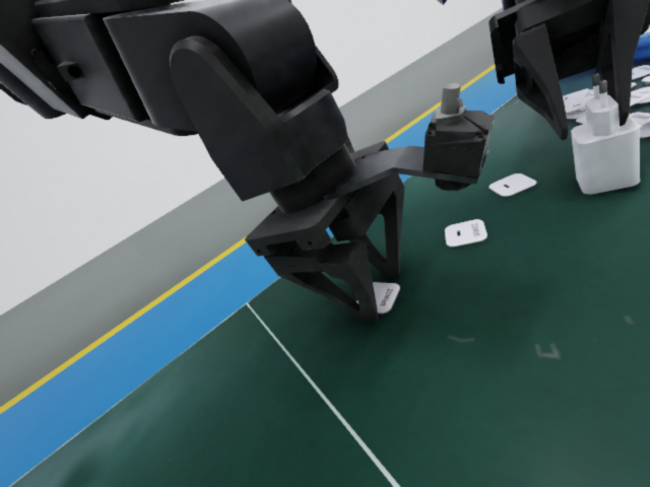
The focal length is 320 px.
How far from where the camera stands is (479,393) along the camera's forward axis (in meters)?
0.163

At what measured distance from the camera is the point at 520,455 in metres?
0.136

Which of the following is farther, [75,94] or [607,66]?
[75,94]

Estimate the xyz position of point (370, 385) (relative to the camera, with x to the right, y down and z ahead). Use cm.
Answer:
(2.8, 8.6, 19.3)

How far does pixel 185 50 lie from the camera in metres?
0.142

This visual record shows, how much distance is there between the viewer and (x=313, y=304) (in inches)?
11.00

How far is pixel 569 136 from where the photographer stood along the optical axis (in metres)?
0.321

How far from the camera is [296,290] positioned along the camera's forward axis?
1.012ft

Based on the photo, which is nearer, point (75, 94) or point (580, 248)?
point (580, 248)

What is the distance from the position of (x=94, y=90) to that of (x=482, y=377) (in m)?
0.319

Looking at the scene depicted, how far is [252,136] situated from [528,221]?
21.9 cm

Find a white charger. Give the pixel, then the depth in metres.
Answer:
[611,163], 0.224 metres

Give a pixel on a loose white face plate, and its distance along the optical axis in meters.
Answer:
(523, 182), 0.288 meters

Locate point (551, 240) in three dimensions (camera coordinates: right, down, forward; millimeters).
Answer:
(160, -2, 223)

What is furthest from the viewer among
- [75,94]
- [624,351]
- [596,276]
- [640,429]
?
[75,94]

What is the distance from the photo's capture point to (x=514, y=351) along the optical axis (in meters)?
0.172

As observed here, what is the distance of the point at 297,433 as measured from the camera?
0.188 m

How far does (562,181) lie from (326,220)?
0.232 metres

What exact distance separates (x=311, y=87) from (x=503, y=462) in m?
0.221
